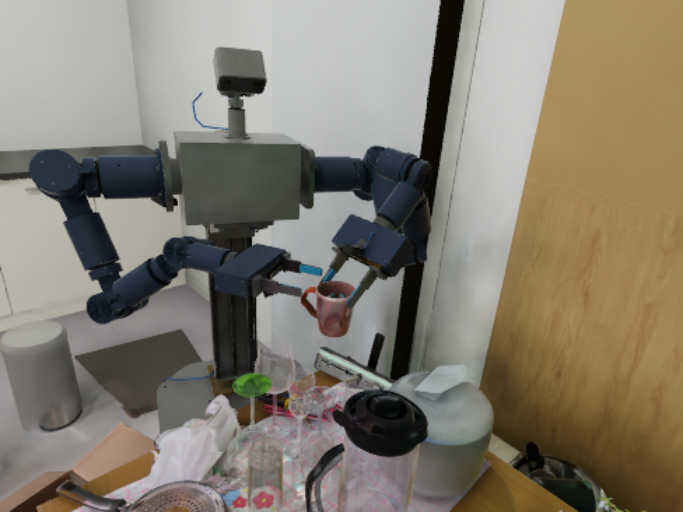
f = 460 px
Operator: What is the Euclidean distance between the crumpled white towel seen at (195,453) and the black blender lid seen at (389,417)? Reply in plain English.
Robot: roughly 0.45 m
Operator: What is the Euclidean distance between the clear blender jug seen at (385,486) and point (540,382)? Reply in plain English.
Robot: roughly 0.86 m
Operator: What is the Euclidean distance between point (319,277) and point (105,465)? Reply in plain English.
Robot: roughly 1.00 m
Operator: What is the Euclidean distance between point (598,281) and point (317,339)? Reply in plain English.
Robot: roughly 1.23 m
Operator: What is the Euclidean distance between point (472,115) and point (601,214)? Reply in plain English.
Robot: roughly 0.48 m
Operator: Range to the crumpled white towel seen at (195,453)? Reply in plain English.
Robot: About 0.95 m.
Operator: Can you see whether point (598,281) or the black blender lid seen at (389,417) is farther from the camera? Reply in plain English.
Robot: Point (598,281) sits farther back.
